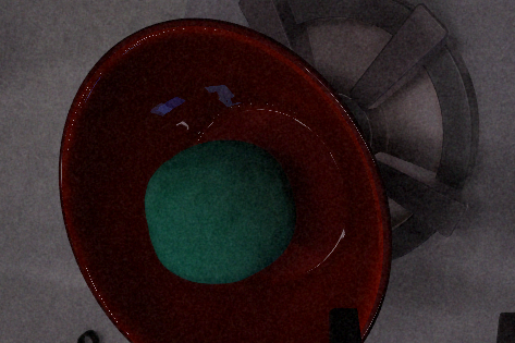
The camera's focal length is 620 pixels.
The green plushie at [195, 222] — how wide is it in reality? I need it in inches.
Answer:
2.5 inches
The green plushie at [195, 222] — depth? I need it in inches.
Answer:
9.8 inches
